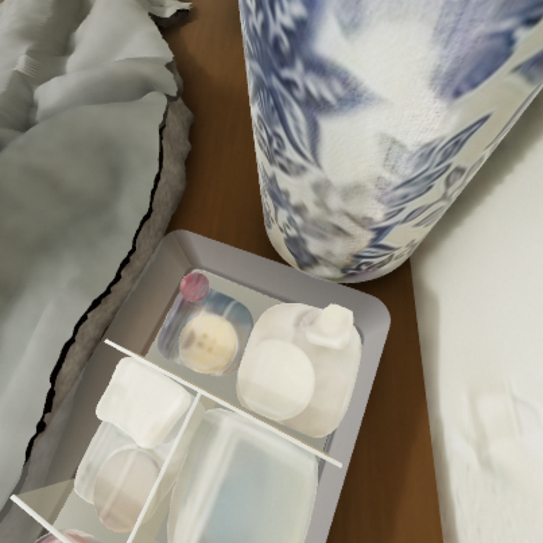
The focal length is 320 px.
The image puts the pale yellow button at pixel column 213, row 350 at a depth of 5 inches.
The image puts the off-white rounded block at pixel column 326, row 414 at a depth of 5 inches.
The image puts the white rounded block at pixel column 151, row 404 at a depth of 4 inches.
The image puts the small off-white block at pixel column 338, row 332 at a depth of 5 inches.
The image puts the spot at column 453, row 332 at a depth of 5 inches.
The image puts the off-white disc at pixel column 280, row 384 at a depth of 5 inches.
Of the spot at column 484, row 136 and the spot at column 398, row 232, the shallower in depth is the spot at column 484, row 136.
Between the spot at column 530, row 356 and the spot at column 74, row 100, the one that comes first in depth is the spot at column 530, row 356.
